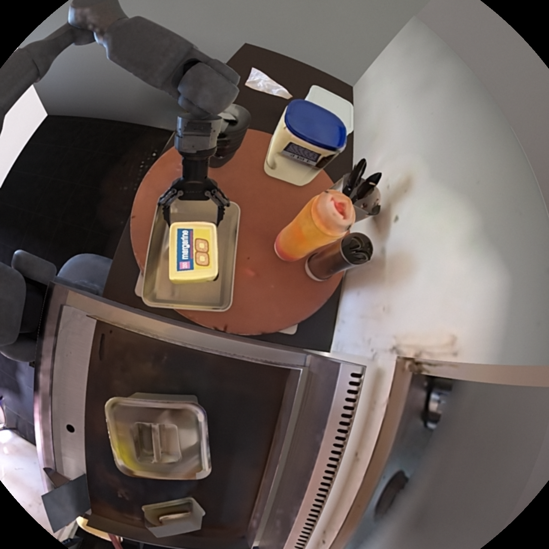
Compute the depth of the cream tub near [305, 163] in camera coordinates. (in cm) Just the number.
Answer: 53.5
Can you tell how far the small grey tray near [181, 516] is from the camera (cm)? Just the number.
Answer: 28.6
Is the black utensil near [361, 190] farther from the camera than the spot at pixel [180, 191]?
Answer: yes
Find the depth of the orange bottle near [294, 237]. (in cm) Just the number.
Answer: 43.1
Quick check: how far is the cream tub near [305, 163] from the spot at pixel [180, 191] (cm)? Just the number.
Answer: 31.1
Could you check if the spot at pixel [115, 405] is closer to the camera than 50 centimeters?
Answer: yes
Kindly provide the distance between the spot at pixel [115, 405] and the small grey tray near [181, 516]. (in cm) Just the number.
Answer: 32.1
